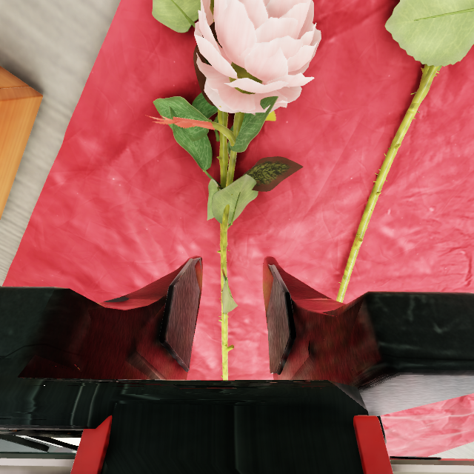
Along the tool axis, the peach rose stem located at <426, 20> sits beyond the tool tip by 2 inches.
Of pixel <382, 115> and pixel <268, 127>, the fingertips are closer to pixel <268, 127>.
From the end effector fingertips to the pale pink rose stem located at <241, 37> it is 4 inches.
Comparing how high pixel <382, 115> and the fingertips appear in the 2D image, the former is higher.
